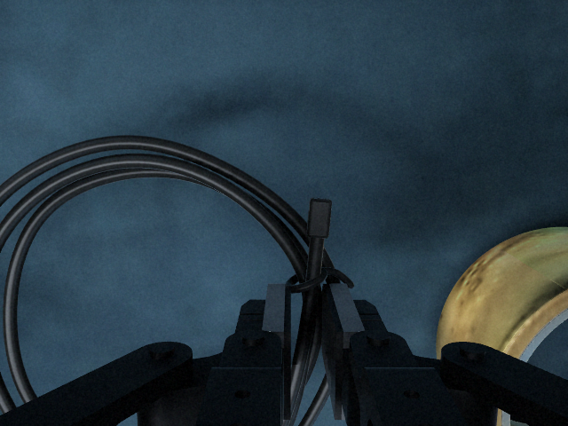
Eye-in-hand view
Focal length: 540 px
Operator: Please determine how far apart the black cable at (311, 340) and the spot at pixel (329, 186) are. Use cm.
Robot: 6.9 centimetres
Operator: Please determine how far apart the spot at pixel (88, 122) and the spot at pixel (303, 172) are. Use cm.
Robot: 8.1 centimetres
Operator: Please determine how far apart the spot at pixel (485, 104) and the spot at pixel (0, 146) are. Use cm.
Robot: 17.9 centimetres
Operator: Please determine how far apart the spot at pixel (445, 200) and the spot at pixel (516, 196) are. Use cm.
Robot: 2.7 centimetres
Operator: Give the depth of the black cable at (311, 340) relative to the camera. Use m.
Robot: 0.152 metres
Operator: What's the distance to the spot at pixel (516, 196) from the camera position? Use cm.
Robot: 20.5 centimetres
